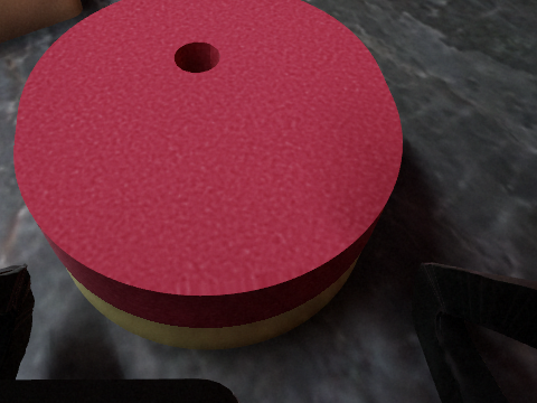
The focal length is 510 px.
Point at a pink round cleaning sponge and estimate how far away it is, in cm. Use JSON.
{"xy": [152, 194], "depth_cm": 11.5}
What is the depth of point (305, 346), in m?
0.132
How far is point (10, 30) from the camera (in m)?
0.200
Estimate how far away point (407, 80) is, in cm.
18.5
